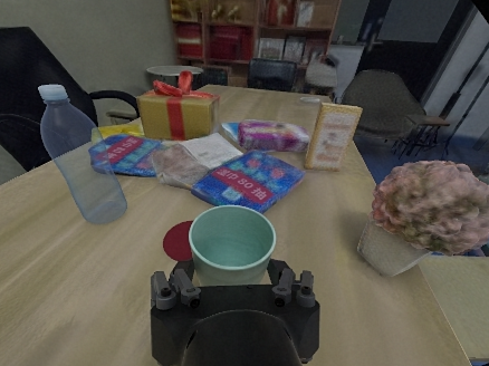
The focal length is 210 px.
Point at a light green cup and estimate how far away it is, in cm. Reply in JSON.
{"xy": [228, 252], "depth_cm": 26.3}
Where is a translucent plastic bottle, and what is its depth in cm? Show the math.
Pixel: (87, 189)
Opposite edges: (53, 100), (113, 220)
Size in pixels = √((113 - 53)² + (220 - 100)²) = 134 px
True size ≈ 19.3 cm
Depth = focal length × true size / size in pixels = 210 × 19.3 / 134 = 30.2 cm
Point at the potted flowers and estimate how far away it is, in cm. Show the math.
Pixel: (442, 201)
Opposite edges: (410, 163), (440, 253)
Size in pixels = √((440 - 410)² + (253 - 163)²) = 95 px
True size ≈ 11.3 cm
Depth = focal length × true size / size in pixels = 210 × 11.3 / 95 = 25.0 cm
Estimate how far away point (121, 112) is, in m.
1.758
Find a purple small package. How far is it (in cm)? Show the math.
Pixel: (293, 141)
Opposite edges: (237, 134), (309, 139)
Size in pixels = √((309 - 237)² + (139 - 134)²) = 72 px
True size ≈ 21.4 cm
Depth = focal length × true size / size in pixels = 210 × 21.4 / 72 = 62.4 cm
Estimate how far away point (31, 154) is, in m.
1.112
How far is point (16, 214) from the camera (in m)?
0.384
